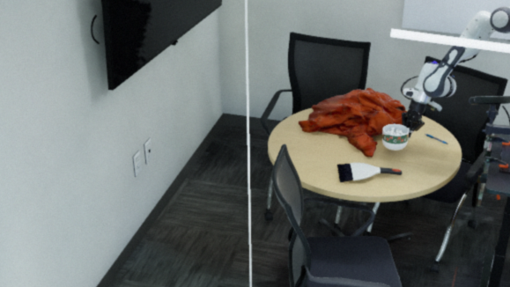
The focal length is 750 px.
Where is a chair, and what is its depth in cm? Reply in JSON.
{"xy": [328, 274], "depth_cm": 316.8}
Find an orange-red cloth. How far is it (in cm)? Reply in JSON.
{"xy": [333, 113], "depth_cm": 363.8}
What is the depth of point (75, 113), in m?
3.143
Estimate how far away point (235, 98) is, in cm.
503.7
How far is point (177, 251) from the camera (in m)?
3.946
